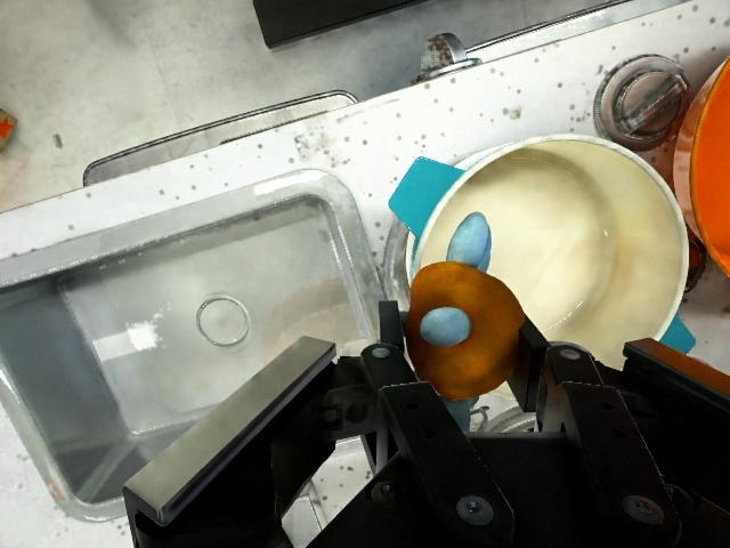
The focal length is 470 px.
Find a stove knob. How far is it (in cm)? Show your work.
Position in the image: (657, 110)
Endpoints: (615, 96), (679, 112)
Size in pixels = √((679 - 615)² + (112 - 96)²) = 66 px
Physical size ≈ 3.6 cm
Distance from the camera = focal length × physical size / size in pixels = 470 × 3.6 / 66 = 25.6 cm
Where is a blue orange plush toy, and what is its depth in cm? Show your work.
Position in the image: (461, 362)
Endpoints: (407, 350), (520, 304)
Size in pixels = √((520 - 407)² + (350 - 304)²) = 122 px
Physical size ≈ 3.9 cm
Distance from the camera = focal length × physical size / size in pixels = 470 × 3.9 / 122 = 15.0 cm
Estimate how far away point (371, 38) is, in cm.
77.4
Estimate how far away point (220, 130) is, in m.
0.386
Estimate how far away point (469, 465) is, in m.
0.078
